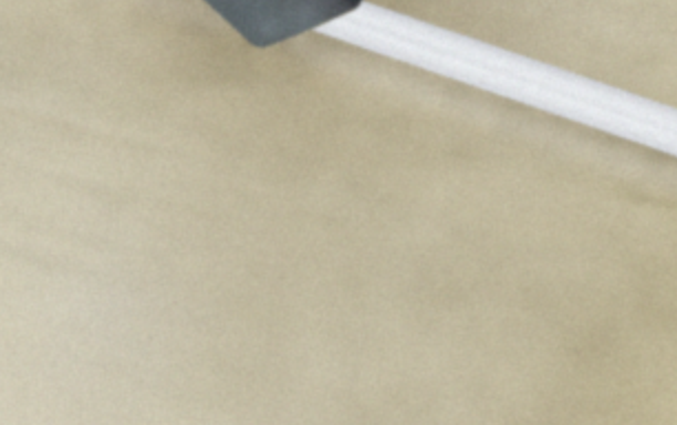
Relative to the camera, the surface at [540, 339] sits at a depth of 57 centimeters.
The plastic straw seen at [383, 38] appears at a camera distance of 59 centimeters.
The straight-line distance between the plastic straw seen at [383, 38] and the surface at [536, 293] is 4 centimeters.
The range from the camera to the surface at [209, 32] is 60 centimeters.
